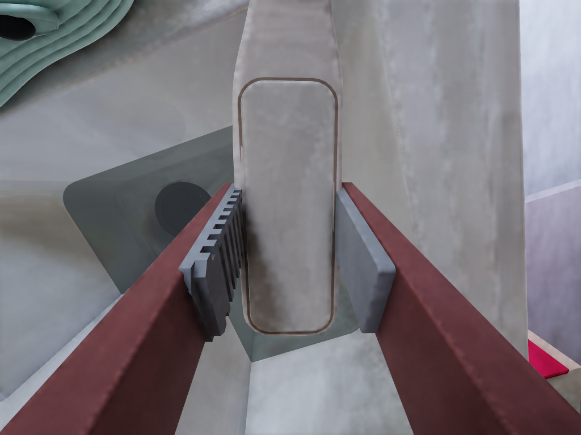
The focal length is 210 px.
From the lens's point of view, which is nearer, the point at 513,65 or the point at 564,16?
the point at 513,65

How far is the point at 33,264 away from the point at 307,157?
0.36 meters

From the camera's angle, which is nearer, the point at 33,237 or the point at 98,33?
the point at 98,33

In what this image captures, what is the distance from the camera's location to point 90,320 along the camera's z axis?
0.940 feet

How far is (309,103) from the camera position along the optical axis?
0.06 meters

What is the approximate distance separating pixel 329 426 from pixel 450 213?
0.31 metres

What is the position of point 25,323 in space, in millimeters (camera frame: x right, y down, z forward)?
(-285, 114, 231)

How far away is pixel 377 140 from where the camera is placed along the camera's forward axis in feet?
0.52

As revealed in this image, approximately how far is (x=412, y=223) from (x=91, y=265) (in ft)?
1.33

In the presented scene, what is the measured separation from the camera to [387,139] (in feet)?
0.49

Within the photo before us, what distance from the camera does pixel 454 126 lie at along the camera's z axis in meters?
0.13

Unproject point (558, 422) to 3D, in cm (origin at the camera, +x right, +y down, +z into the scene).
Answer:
(2.3, 1.8, 1.8)

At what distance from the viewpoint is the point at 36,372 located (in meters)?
0.23

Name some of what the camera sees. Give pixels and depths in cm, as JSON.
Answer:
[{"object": "scrub brush", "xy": [292, 59], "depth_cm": 6.0}]

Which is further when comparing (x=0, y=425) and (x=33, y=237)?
(x=33, y=237)

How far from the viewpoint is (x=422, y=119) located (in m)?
0.14

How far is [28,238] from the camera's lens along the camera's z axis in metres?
0.25

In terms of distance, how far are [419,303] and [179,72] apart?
0.20 metres
